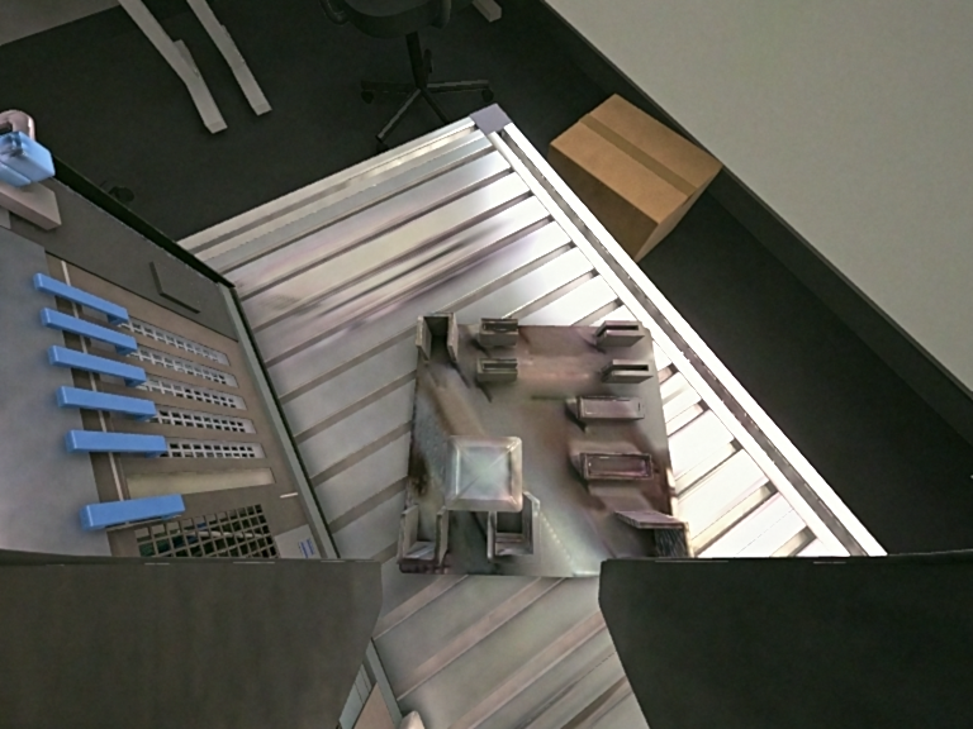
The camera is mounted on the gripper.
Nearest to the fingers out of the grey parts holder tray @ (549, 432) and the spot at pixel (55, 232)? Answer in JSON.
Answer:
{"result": "grey parts holder tray @ (549, 432)"}
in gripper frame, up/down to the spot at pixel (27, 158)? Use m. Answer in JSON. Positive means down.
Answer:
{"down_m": -0.131}
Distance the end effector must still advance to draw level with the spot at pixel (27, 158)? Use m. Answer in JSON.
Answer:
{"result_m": 0.092}
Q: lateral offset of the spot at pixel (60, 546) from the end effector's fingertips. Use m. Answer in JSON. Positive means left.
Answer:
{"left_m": 0.141}
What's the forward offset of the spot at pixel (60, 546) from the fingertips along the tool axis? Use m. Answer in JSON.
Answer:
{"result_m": 0.027}
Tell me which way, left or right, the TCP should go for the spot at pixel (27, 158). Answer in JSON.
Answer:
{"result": "left"}
